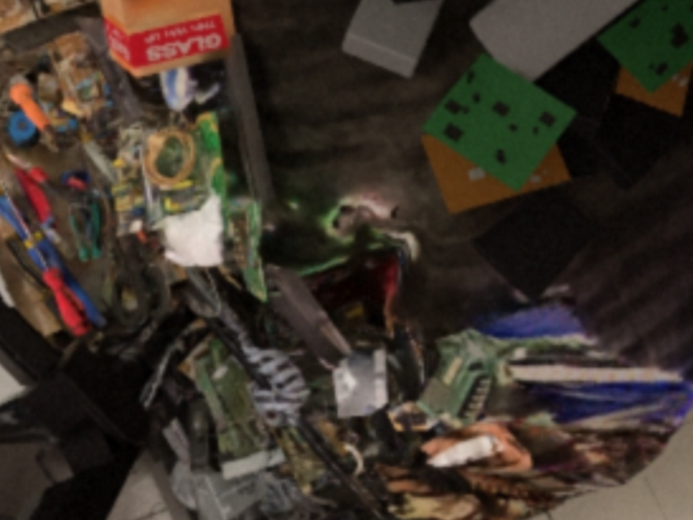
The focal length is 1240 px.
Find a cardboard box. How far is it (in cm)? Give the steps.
Pixel: (186, 11)
Edge pixels: (106, 28), (230, 4)
Apparent size = sqrt((230 - 106)**2 + (28 - 4)**2) = 126 px
True size ~ 18.9 cm
Depth = focal length * true size / apparent size = 1240 * 18.9 / 126 = 186.0 cm
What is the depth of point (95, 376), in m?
1.768
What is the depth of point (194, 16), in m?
1.850
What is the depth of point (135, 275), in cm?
200.7
